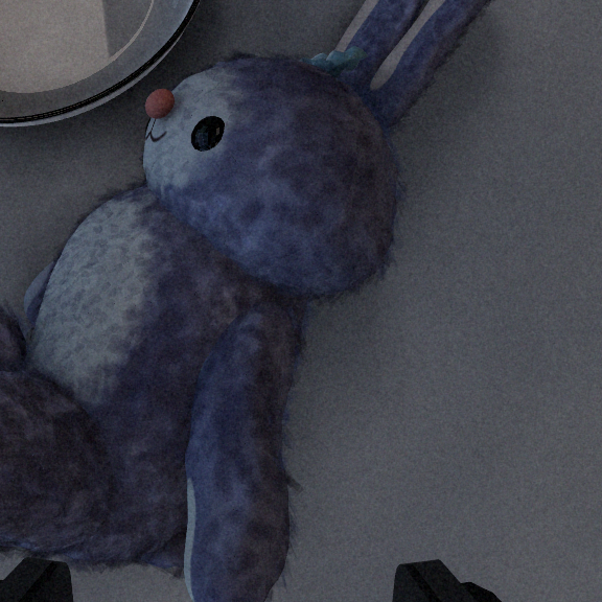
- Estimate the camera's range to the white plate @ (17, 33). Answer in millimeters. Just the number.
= 232
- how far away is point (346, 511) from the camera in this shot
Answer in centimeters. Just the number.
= 27.1
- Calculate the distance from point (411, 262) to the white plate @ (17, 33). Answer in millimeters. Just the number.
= 248
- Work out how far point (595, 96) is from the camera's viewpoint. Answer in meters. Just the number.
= 0.321
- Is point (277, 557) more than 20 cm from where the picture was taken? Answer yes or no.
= no
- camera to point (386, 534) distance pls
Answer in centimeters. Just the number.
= 27.6
